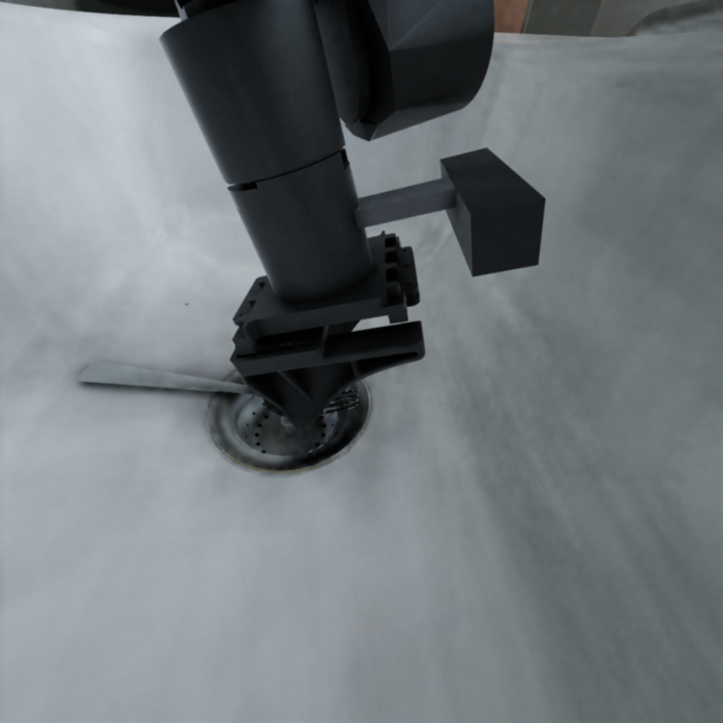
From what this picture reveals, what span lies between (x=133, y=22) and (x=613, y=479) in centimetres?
49.9

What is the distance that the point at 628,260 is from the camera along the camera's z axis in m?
0.16

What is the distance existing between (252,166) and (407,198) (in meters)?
0.07

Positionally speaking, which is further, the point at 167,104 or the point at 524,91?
the point at 167,104

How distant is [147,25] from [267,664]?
479mm

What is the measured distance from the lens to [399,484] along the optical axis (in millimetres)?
197

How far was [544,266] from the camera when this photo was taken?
22.0 cm

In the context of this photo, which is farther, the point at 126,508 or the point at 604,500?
the point at 126,508

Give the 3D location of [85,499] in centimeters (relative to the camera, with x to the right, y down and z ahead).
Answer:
(-15.0, 7.5, 18.4)

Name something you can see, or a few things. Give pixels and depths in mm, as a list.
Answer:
- utensil [155,378]: 246 mm

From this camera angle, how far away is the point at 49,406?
22.3 cm

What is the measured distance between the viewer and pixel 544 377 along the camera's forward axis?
0.21 m

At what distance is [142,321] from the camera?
302mm

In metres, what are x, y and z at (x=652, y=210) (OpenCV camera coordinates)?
(0.127, -0.066, 0.148)

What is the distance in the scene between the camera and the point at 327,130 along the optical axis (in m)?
0.13

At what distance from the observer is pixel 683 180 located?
13.6 centimetres

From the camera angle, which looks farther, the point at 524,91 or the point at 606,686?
the point at 524,91

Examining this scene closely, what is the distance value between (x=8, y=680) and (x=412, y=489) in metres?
0.18
